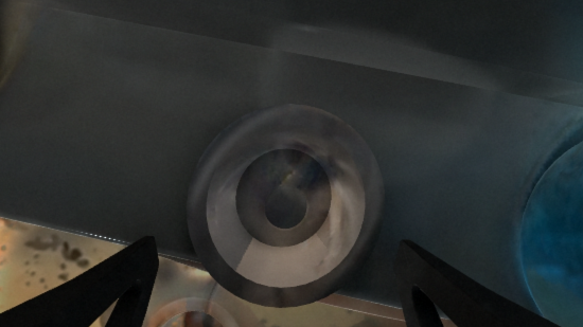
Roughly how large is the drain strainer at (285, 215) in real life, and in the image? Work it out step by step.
Real span ≈ 6.6 cm
Edge pixels: (285, 105), (285, 307)
Span in pixels = 307 - 105 = 202 px
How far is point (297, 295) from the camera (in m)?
0.104
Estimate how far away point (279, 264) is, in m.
0.117
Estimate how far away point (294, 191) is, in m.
0.101
